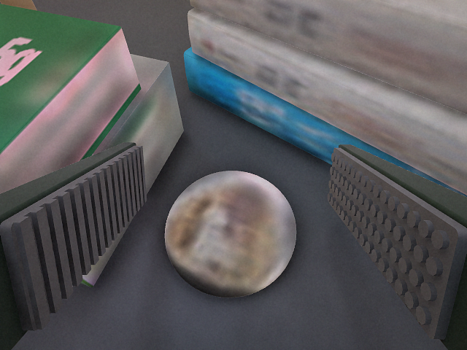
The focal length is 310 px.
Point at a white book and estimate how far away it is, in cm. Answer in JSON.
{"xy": [398, 111], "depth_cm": 11.5}
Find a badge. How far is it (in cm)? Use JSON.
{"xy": [213, 215], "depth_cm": 14.0}
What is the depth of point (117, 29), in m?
0.107
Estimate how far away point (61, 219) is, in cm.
6.4
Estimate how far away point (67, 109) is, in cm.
9.4
